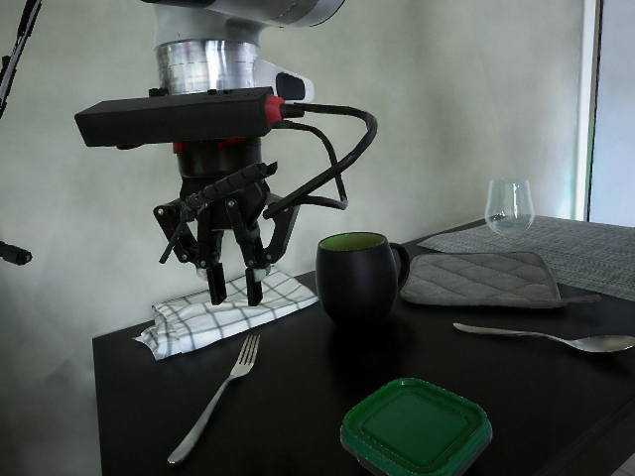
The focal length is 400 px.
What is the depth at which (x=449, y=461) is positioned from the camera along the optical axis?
0.254m

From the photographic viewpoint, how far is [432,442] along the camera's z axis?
0.908 feet

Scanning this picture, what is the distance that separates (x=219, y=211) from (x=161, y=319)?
0.264m

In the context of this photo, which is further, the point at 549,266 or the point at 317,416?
the point at 549,266

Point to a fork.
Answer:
(192, 438)

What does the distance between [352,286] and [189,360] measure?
0.218 metres

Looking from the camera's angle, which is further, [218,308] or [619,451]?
[218,308]

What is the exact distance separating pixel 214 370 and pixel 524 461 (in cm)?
31.6

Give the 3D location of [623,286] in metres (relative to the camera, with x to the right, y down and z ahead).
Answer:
(0.406, 0.064, 0.537)

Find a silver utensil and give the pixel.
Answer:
(586, 344)

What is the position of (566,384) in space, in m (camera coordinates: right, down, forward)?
(0.225, 0.133, 0.367)

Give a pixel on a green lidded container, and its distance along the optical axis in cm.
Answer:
[363,459], 27.5 cm

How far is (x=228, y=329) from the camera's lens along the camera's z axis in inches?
20.90

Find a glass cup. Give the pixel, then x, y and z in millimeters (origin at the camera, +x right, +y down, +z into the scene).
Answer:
(510, 212), at (369, -48, 774)

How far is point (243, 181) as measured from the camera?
0.246 meters

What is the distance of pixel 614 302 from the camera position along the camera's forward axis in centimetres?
50.0

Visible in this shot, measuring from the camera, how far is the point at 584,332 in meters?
0.444

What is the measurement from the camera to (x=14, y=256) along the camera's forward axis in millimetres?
262

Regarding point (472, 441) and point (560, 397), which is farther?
point (560, 397)

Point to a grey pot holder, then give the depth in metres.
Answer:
[495,281], 0.584 metres

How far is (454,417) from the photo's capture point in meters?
0.297

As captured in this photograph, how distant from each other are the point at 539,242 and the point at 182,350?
646 mm

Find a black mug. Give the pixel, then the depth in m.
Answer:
(359, 286), 0.473 m
